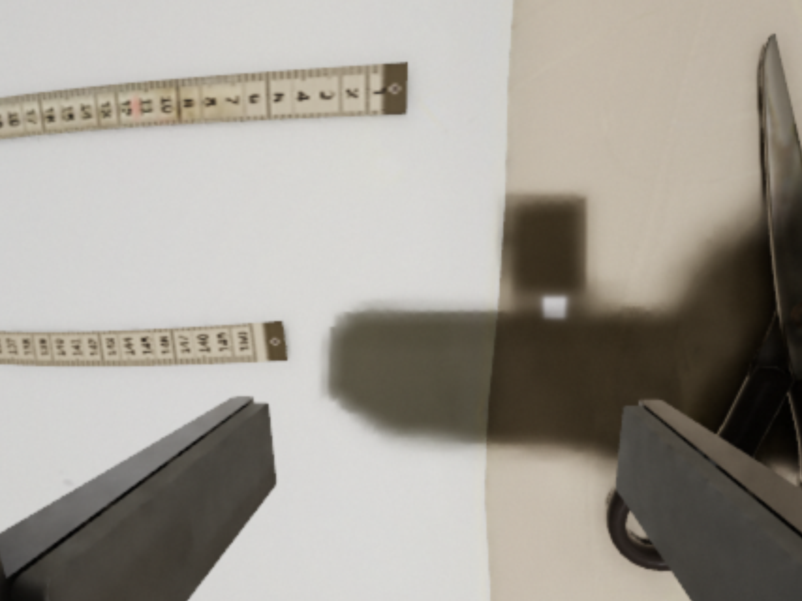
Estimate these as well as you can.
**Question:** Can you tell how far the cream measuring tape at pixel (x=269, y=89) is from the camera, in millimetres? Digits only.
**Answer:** 169

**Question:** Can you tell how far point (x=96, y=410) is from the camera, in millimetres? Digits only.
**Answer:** 217

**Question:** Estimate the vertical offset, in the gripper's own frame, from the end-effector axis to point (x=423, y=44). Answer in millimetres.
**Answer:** 107 up

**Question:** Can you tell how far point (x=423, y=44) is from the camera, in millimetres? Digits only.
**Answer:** 157

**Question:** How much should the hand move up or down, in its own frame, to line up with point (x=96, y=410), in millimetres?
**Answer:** 39 down

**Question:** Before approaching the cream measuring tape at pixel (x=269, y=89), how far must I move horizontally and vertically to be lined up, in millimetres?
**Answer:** 69 left / 96 up

